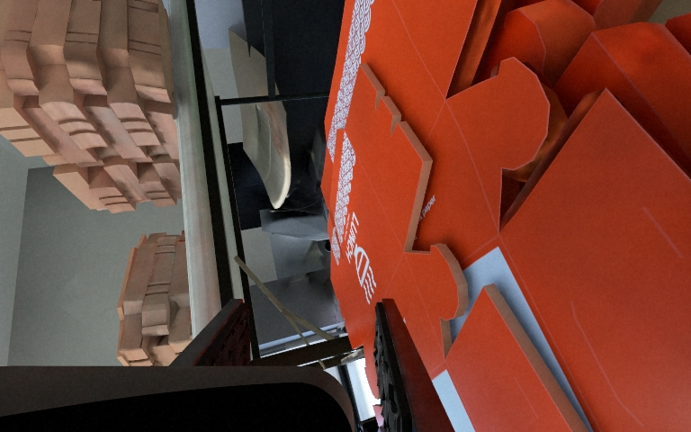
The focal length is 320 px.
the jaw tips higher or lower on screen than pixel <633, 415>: higher
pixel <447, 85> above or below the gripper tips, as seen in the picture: above
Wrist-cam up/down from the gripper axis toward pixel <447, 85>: up
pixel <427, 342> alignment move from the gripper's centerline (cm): 6.7 to the right and 6.1 down
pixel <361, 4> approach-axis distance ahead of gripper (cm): 16.3
